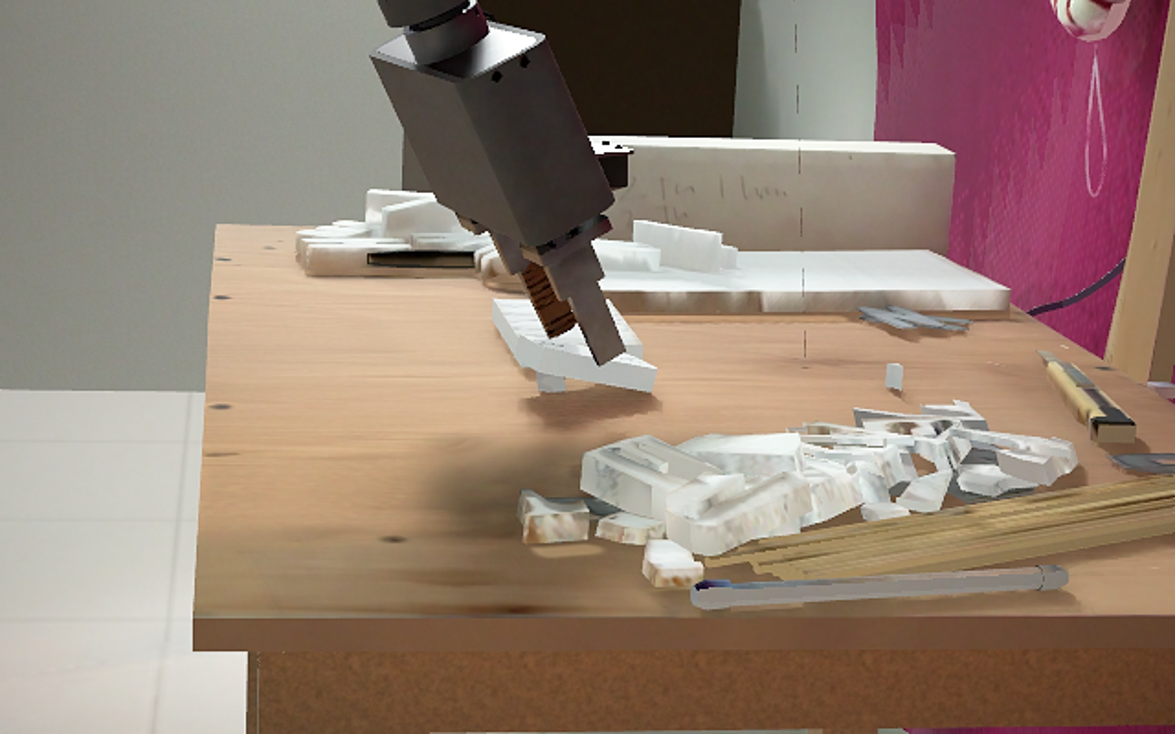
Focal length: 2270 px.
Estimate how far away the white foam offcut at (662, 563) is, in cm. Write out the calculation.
True span ≈ 2.1 cm
Opposite edges: (642, 563), (700, 563)
Apparent span = 700 − 642 = 58 px
Depth = focal length × true span ÷ apparent span = 2270 × 2.1 ÷ 58 = 82.2 cm
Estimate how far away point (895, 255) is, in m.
1.459
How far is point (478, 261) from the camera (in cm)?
139.7
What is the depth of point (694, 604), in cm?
79.6
